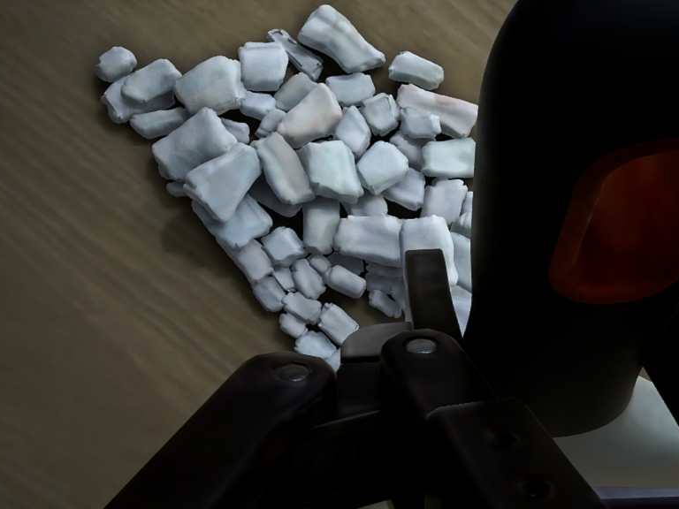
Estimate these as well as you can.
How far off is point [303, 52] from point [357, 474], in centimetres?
26.2 centimetres.

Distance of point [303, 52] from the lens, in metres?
0.359 metres.

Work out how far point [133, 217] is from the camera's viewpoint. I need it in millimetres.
365 millimetres.

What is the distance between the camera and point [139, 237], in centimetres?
36.5 centimetres.

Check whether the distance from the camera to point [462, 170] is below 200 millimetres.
No.

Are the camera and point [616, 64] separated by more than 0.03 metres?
Yes.

